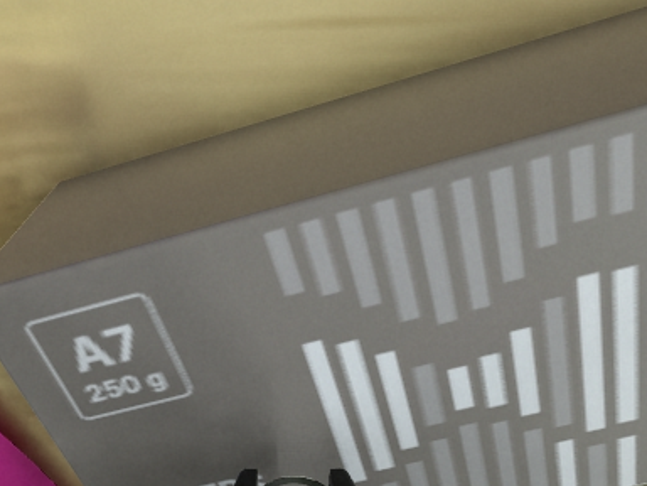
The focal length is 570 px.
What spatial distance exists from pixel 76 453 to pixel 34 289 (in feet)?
0.14

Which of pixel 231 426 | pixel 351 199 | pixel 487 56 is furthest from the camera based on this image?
pixel 487 56

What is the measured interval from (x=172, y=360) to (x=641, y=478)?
111 mm

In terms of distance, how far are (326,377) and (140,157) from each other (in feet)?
0.25

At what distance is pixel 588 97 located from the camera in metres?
0.10

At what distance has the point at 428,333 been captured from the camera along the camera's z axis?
0.372ft

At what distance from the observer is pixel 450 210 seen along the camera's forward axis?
3.98 inches

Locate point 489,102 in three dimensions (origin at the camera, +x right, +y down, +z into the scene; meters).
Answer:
(0.033, -0.028, 0.115)

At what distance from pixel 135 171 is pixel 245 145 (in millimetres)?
30

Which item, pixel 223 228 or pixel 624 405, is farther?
pixel 624 405

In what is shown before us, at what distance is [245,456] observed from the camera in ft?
0.41

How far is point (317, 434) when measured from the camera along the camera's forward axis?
124 mm

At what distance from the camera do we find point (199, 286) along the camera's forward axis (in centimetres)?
10.4

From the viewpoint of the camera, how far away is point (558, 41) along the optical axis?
0.452 feet

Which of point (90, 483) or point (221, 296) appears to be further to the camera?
point (90, 483)

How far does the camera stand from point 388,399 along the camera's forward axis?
12.1 centimetres

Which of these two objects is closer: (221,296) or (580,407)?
(221,296)

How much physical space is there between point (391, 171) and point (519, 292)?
0.115 feet

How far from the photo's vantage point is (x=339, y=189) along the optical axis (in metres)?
0.10

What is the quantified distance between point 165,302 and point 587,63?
0.317ft

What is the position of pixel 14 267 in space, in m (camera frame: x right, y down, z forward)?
(-0.060, 0.005, 0.107)

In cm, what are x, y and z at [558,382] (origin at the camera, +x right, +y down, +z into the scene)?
(4.8, 2.9, 12.2)

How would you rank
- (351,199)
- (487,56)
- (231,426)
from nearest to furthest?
(351,199) < (231,426) < (487,56)
